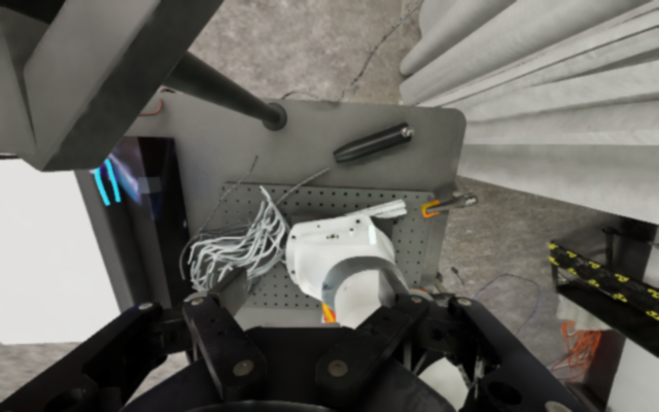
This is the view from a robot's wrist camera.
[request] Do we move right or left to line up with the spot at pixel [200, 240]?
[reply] Left, no doubt.
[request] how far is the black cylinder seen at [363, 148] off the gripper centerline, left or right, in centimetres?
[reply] My estimate is 7.5 centimetres right.
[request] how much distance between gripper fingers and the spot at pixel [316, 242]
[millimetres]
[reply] It measures 246 millimetres.
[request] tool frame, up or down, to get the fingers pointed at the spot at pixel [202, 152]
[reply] Shift up.
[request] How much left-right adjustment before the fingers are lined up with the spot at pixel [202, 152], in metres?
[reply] Probably 0.253 metres left.
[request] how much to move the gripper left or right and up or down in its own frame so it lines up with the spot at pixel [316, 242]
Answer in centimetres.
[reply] It's 1.3 centimetres left and 4.3 centimetres down in the gripper's frame.
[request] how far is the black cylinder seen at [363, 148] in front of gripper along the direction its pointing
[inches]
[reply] I'd say 11.1 inches.
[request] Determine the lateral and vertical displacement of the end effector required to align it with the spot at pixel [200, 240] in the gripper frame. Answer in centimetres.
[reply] You'd move 27.8 centimetres left and 6.4 centimetres down.
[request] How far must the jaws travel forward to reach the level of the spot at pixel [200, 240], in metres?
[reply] Looks like 0.339 metres.
